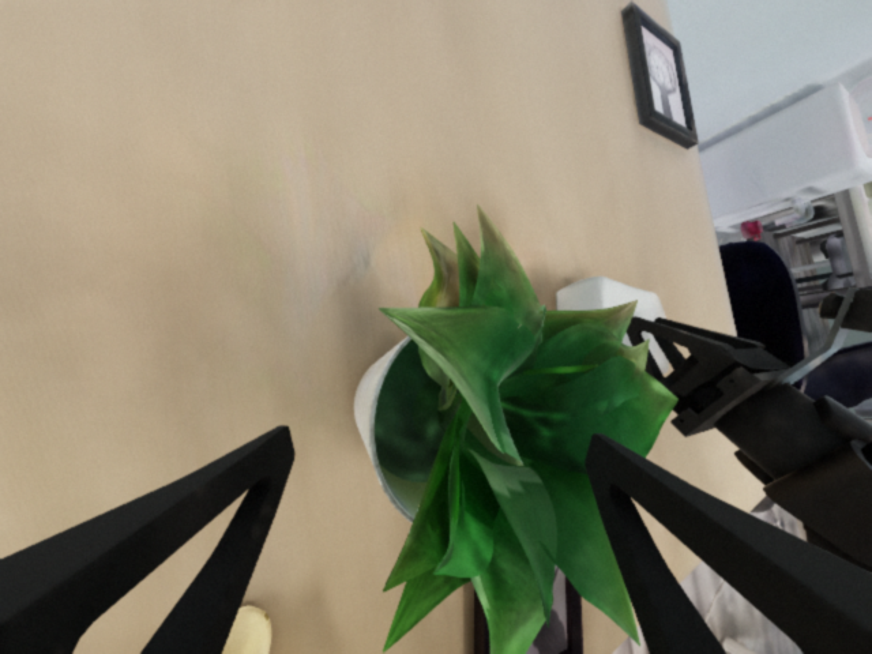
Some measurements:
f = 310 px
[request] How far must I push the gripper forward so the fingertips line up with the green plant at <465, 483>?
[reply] 0.008 metres
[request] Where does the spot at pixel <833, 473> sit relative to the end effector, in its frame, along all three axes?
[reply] right: 0.230 metres, down: 0.074 metres, forward: 0.054 metres
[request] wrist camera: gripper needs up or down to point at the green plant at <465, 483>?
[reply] down
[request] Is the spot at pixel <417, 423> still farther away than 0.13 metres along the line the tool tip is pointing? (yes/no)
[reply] no
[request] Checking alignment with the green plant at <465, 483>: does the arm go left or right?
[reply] right
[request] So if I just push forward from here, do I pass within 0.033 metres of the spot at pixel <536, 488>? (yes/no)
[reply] no
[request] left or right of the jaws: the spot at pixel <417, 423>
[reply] left
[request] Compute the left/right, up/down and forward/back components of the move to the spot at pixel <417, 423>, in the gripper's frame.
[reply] left: 0.013 metres, down: 0.044 metres, forward: 0.059 metres
